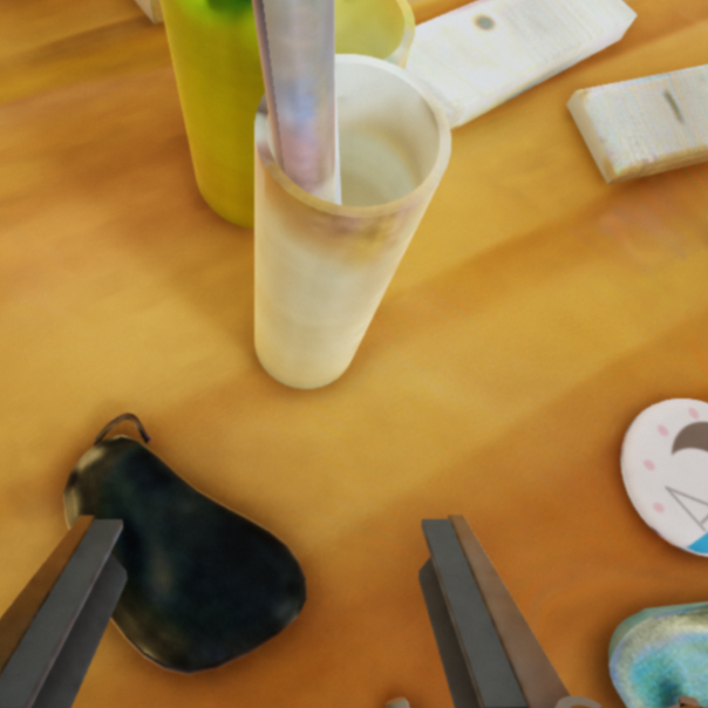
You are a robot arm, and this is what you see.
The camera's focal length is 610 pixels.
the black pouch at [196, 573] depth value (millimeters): 186
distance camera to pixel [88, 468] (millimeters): 193
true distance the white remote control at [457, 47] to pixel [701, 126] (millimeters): 117
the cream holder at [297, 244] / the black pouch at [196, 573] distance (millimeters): 114
